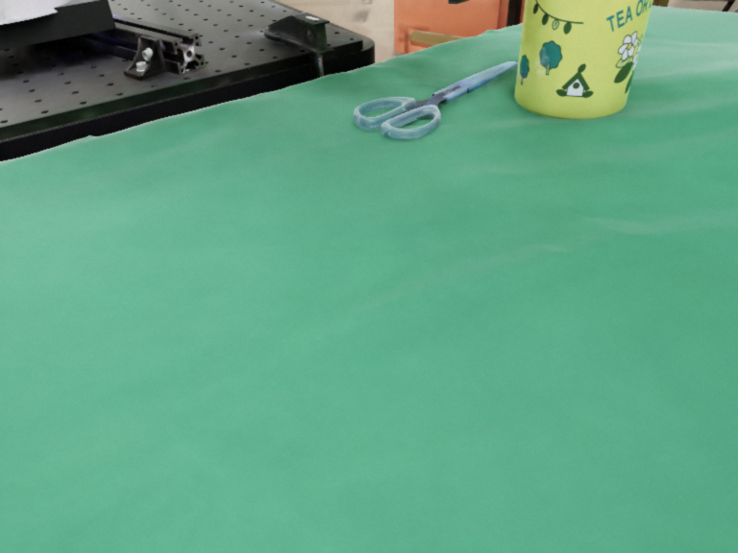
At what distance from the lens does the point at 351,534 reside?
17.4cm

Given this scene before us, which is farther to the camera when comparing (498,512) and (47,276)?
(47,276)

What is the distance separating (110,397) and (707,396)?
0.763 feet

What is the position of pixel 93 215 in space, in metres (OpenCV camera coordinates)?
(-0.165, -0.037, 0.329)

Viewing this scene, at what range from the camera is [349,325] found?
0.241 m

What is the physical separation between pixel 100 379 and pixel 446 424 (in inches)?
5.62

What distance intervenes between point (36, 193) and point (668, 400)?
0.372m

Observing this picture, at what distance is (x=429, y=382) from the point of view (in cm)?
22.1

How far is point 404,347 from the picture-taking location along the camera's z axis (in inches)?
9.31

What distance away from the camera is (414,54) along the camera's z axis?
0.532 metres

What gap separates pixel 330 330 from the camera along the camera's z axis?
239 mm

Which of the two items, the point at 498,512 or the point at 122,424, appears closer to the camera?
the point at 498,512

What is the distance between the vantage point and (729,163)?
0.337 meters

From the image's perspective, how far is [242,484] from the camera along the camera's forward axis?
189mm

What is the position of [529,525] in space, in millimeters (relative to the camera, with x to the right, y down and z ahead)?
(51, 79, 174)

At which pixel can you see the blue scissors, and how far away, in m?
[394, 119], 0.399 m

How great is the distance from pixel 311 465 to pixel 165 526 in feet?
0.165

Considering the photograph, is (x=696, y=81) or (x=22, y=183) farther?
(x=696, y=81)
